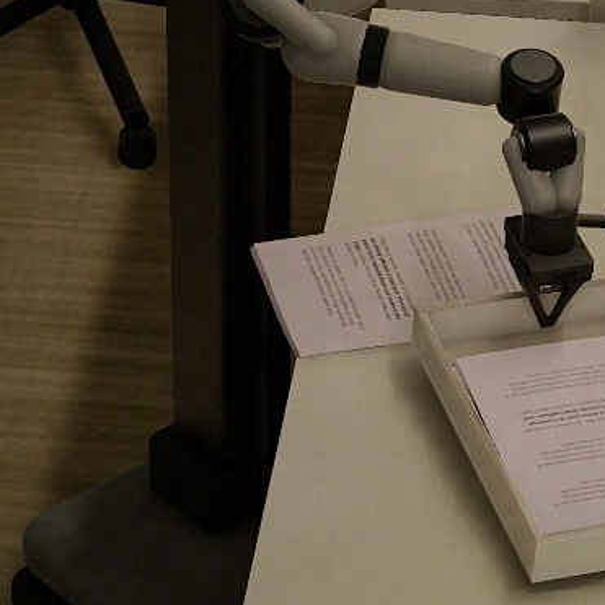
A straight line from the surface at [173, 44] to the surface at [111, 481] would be 0.65 meters long.
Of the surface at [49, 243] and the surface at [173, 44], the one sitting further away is the surface at [49, 243].
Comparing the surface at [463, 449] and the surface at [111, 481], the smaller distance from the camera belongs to the surface at [463, 449].
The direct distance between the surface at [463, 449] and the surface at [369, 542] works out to 0.18 meters.
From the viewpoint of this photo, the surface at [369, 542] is 4.24 meters away.
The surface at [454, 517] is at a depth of 4.27 meters.
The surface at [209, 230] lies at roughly 5.08 meters from the camera.
